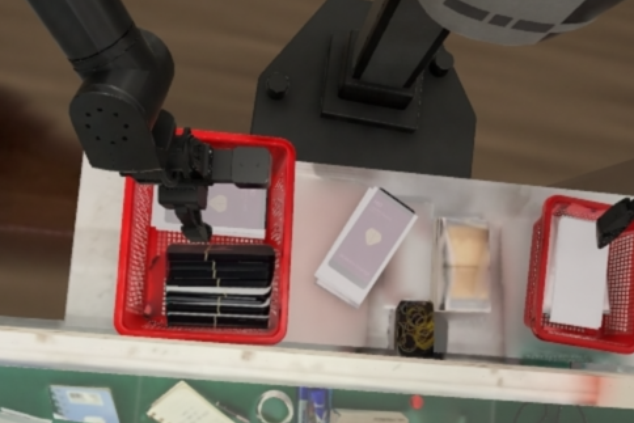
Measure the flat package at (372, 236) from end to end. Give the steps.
Physical size ~ 17.3 cm
Opposite edges: (339, 286), (397, 201)
Size in the image = sqrt((397 - 339)**2 + (286 - 201)**2) = 103 px
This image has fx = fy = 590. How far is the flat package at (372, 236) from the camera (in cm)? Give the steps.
Distance from the camera = focal length * physical size / size in the image = 590 * 17.3 / 103 = 99.1 cm
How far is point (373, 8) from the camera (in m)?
1.213
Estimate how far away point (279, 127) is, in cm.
148.0
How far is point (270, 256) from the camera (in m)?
0.901
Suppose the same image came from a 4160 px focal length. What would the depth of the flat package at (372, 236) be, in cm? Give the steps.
Distance from the camera = focal length * physical size / size in the image = 4160 * 17.3 / 103 = 698.7 cm
